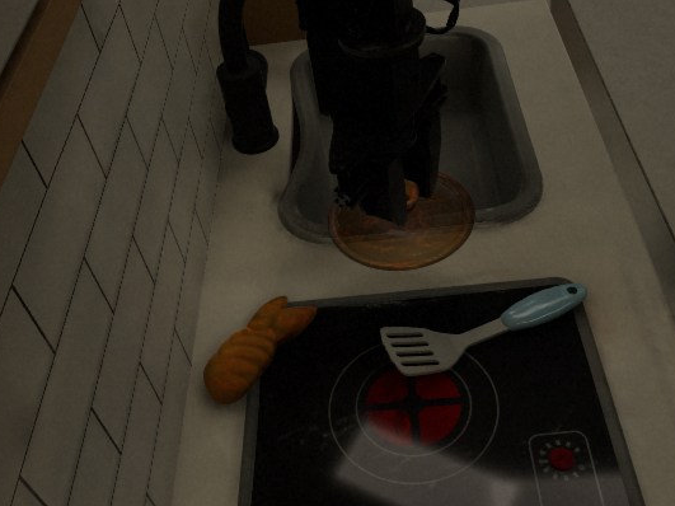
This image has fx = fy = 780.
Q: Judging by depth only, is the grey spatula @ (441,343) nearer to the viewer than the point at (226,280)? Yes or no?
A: yes
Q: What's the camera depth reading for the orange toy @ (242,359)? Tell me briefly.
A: 43.8 cm, roughly.
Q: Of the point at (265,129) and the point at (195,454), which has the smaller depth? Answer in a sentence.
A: It looks like the point at (195,454) is nearer.
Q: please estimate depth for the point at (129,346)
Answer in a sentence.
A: Its depth is about 36.3 cm.
